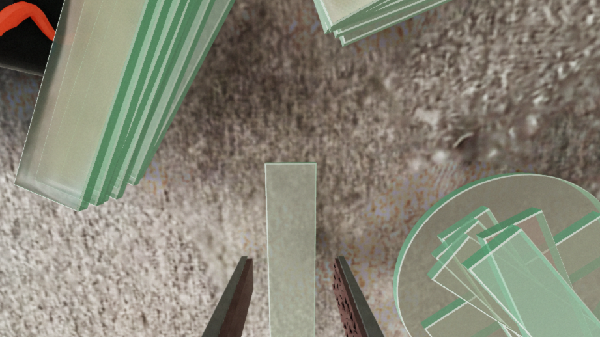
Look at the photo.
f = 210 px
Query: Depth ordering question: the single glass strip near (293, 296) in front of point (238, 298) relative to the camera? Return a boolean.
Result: false
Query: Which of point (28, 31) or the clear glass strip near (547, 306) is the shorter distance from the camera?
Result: point (28, 31)
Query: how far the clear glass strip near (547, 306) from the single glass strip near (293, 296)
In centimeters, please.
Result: ~12.8 cm
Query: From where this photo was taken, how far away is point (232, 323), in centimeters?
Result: ~7.7 cm
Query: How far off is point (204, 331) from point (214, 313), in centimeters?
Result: ~0.8 cm
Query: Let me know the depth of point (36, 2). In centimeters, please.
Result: ~8.1 cm
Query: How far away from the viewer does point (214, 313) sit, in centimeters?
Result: ~7.9 cm
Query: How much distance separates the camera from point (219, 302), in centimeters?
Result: ~8.4 cm
